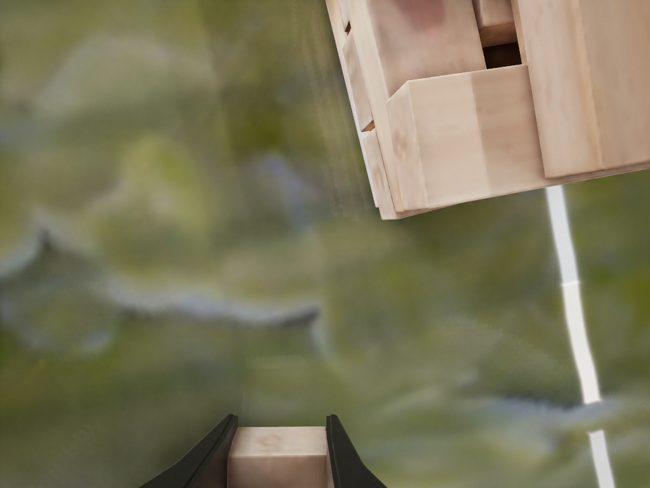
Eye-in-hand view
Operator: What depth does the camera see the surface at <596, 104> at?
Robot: The camera is 7.0 cm from the surface at <596, 104>.
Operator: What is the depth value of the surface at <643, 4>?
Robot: It's 7.0 cm away.
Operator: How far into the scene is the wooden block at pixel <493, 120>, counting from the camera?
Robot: About 8.3 cm.
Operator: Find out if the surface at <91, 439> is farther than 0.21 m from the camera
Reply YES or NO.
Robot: NO
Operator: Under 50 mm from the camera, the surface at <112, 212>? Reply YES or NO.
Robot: NO
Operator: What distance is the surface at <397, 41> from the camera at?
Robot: 9.5 cm from the camera.
